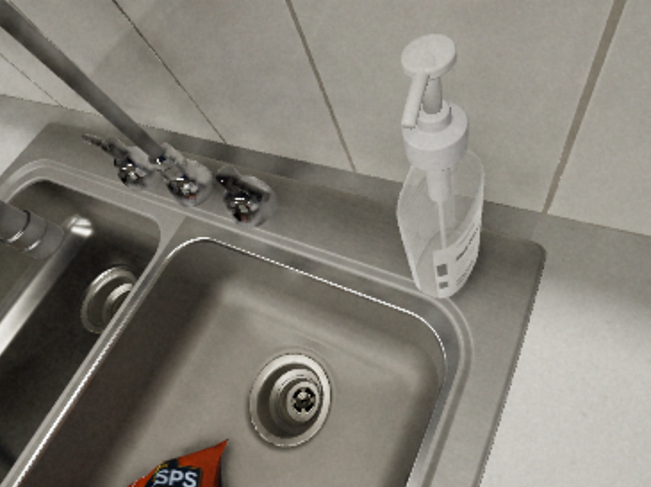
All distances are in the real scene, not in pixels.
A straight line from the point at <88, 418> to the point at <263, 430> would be 7.8 inches long.
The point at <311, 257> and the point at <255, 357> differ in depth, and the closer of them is the point at <311, 257>.
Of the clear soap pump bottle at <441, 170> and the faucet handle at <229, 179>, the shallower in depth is the clear soap pump bottle.
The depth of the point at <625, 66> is 7.9 inches.
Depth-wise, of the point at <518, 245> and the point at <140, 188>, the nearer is the point at <518, 245>.
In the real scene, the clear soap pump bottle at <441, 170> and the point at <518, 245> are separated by 6.8 inches, point to point.
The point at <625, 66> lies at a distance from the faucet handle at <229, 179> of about 13.0 inches.
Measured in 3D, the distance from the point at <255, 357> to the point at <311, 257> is 7.6 inches.
